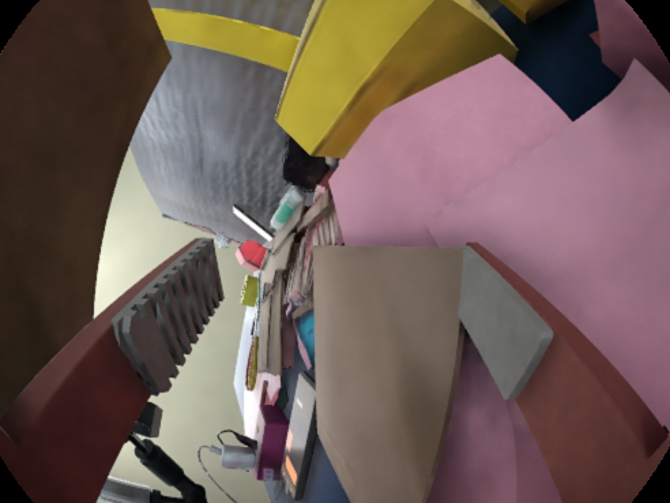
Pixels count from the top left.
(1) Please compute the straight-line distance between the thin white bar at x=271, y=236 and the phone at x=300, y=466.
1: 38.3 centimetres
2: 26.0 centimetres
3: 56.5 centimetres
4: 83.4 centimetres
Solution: 3: 56.5 centimetres
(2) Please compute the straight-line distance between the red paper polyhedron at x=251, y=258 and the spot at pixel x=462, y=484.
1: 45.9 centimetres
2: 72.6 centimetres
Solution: 2: 72.6 centimetres
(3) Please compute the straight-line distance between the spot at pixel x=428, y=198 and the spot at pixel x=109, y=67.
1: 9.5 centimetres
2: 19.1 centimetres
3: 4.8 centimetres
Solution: 2: 19.1 centimetres
